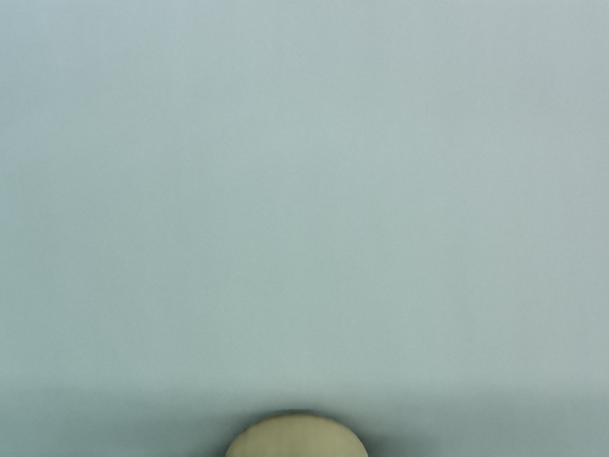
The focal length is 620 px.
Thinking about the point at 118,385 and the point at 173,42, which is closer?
the point at 173,42

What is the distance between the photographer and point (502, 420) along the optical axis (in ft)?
0.34

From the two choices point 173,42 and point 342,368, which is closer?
point 173,42

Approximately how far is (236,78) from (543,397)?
0.231 feet

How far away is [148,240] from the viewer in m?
0.09

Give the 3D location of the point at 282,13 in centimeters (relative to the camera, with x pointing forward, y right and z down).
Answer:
(7.3, -0.3, -2.5)

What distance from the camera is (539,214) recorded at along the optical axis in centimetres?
8.6

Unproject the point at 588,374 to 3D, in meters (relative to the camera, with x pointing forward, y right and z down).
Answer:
(0.099, 0.045, 0.023)

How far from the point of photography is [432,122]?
0.259 ft

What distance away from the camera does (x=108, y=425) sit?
0.10 metres

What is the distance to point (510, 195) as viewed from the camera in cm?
8.4

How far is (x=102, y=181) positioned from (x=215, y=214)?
0.01 meters

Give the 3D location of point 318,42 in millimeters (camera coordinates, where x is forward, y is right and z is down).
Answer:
(74, 2, -22)

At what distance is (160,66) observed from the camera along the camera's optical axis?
75 millimetres

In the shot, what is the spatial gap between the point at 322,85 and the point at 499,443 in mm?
69

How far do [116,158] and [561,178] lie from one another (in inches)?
2.32

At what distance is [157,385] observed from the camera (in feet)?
0.32

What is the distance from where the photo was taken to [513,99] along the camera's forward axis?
7.8 centimetres

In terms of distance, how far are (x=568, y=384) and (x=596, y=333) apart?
0.40 inches

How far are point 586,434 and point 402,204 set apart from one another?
0.06 meters
